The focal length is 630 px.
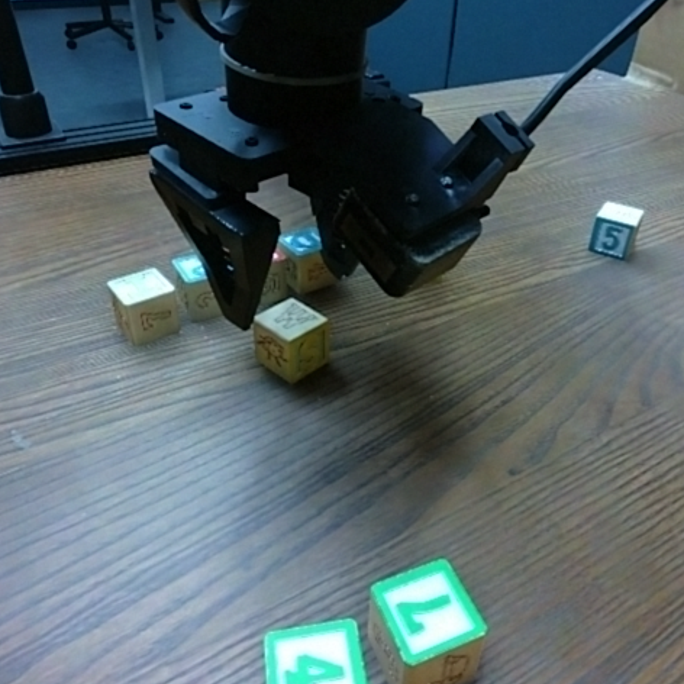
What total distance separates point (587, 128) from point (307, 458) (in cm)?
59.4

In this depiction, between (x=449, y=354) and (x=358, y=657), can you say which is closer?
(x=358, y=657)

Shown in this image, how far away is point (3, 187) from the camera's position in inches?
21.56

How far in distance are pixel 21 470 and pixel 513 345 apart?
269 mm

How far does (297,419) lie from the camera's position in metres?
0.33

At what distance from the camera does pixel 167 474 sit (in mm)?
296

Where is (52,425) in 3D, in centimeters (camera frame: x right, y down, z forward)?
(-14.3, 4.1, 32.1)

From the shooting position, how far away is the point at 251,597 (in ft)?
0.81

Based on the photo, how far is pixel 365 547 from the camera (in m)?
0.27

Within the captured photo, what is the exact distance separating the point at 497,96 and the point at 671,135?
223 mm

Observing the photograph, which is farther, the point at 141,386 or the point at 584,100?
the point at 584,100

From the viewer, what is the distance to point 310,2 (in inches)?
6.04

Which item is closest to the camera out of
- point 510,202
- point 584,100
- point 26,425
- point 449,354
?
point 26,425

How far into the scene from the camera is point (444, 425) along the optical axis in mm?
323

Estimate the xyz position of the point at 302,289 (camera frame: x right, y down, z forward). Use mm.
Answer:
(-26, -35, 416)

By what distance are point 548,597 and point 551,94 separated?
192mm

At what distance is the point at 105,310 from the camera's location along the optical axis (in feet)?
1.32
